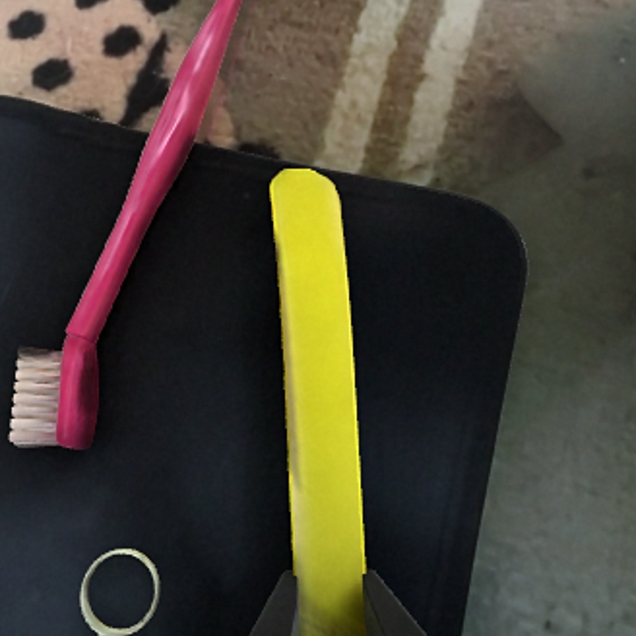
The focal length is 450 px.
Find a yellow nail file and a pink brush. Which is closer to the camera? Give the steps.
Yellow nail file: at (324, 617), depth ≈ 9.6 cm
Pink brush: at (53, 394), depth ≈ 12.9 cm
Compare the depths: 9.6 < 12.9
Closer to the camera: yellow nail file
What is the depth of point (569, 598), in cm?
12.1
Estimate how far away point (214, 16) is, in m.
0.157
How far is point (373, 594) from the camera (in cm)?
8.8
